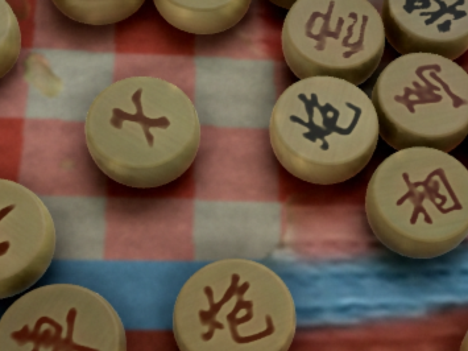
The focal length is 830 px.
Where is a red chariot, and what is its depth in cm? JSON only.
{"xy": [73, 326], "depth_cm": 17.1}
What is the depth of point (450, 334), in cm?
19.1
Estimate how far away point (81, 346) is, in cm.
17.0
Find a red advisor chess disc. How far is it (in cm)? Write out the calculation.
Position in the image: (125, 124)
Opposite edges: (86, 131), (200, 131)
Apparent size = 200 − 86 = 114 px
True size ≈ 2.6 cm
Depth = focal length × true size ÷ apparent size = 830 × 2.6 ÷ 114 = 18.9 cm
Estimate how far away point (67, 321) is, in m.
0.172
